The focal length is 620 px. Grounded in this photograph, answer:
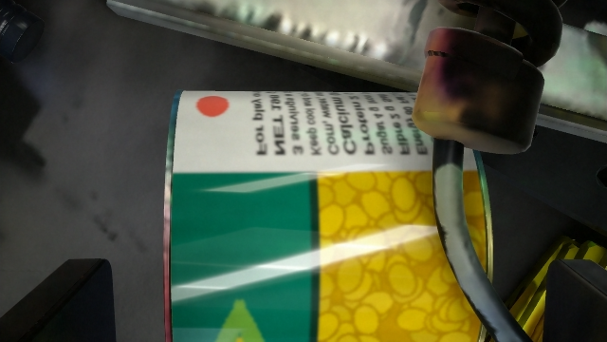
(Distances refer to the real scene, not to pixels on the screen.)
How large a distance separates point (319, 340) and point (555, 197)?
0.287ft

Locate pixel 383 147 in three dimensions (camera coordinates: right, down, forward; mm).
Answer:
(14, -4, 111)

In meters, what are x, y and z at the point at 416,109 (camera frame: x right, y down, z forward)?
(0.017, -0.009, 0.092)

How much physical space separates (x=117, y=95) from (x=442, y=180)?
95 millimetres

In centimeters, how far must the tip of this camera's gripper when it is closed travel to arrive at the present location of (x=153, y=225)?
6.6

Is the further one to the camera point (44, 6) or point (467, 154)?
point (44, 6)

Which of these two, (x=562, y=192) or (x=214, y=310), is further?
(x=562, y=192)

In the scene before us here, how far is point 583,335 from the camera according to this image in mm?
91

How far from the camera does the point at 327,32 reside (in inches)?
4.41

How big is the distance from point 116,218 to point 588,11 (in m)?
0.122

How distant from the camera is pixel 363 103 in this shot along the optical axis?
0.397 feet

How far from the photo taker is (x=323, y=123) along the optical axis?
114mm

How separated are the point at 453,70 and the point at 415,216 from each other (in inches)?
1.12

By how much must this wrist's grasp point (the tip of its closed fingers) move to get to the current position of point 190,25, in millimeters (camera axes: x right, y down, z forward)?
(-29, -53, 19)

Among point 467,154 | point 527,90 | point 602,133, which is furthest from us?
point 602,133

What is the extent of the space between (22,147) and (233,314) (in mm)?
86

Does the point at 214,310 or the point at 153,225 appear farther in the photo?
the point at 153,225

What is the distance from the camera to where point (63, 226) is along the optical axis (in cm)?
16.0

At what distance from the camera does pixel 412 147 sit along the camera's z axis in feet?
0.365

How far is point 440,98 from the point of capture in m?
0.088

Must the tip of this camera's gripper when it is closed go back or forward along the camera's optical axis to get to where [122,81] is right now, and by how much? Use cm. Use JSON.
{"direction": "forward", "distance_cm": 4.5}

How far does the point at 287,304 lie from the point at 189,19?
0.191 ft

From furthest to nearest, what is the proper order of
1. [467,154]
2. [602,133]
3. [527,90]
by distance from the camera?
[602,133] → [467,154] → [527,90]

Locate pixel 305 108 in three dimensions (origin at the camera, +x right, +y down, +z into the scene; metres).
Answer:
(0.000, -0.012, 0.117)

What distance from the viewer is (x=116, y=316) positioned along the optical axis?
16.4 cm

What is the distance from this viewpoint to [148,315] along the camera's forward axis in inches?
6.49

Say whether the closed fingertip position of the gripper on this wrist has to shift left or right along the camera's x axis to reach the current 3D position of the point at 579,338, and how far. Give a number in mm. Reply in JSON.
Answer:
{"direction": "right", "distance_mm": 36}
